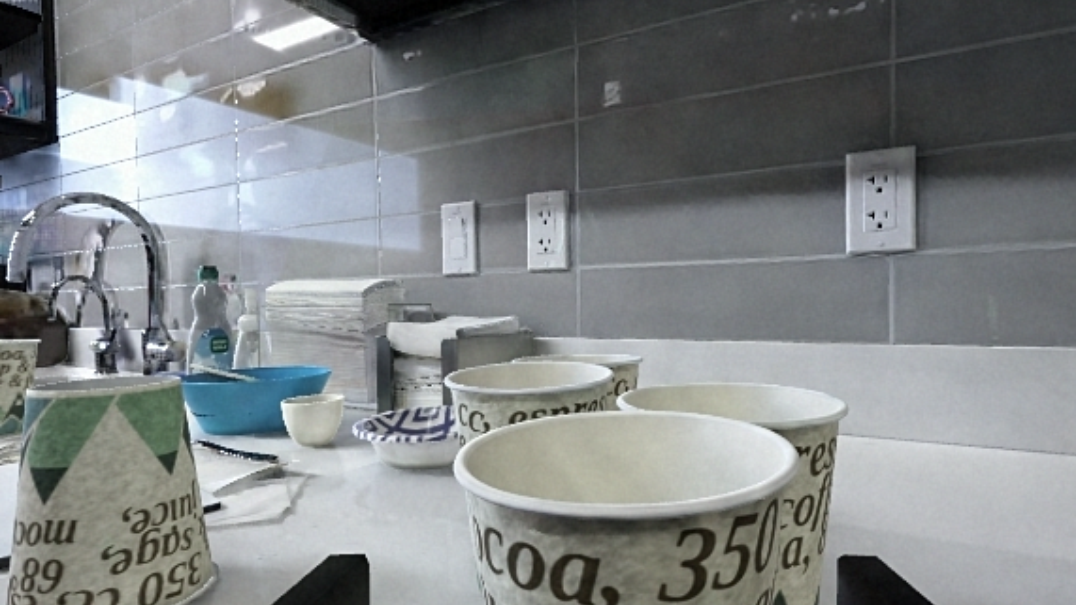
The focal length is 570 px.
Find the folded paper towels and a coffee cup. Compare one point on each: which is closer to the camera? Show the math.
Folded paper towels: at (323, 283), depth ~ 92.3 cm
Coffee cup: at (566, 539), depth ~ 11.5 cm
Compare the depths: 11.5 < 92.3
Answer: coffee cup
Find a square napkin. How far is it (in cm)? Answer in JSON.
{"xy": [419, 332], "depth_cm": 73.4}
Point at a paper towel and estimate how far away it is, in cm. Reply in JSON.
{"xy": [247, 500], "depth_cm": 44.8}
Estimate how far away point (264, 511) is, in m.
0.42
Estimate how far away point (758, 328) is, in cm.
70.6
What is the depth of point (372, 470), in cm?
53.5
